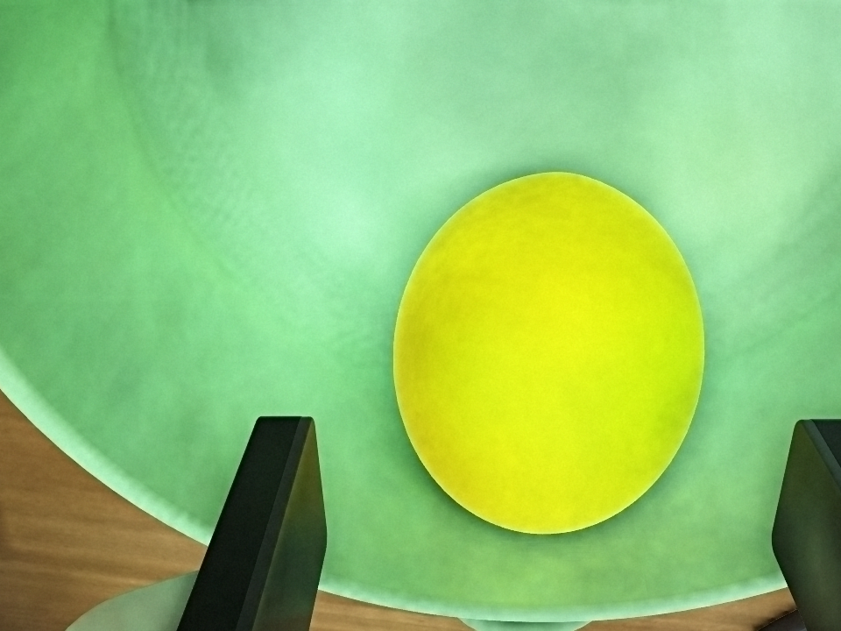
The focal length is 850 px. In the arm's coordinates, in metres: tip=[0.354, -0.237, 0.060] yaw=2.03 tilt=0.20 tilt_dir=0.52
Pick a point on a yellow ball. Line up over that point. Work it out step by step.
Yellow ball: pixel (518, 301)
Where the gripper would land: (546, 432)
Error right in the image ≈ -0.004 m
Error up in the image ≈ 0.014 m
Image right, in the arm's axes = (cos(yaw), sin(yaw)) = (cos(2.03), sin(2.03)) = (-0.443, 0.896)
Image up, in the arm's axes = (-sin(yaw), cos(yaw)) = (-0.896, -0.443)
Move = error right × image right + error up × image up = -0.004 × (-0.443, 0.896) + 0.014 × (-0.896, -0.443) = (-0.011, -0.010) m
Goal = tip + move = (0.354, -0.237) + (-0.011, -0.010) = (0.343, -0.247) m
Distance to move = √((-0.011)² + (-0.010)²) = 0.015 m
Already lined up (within 0.02 m)? 0.015 < 0.02, so yes
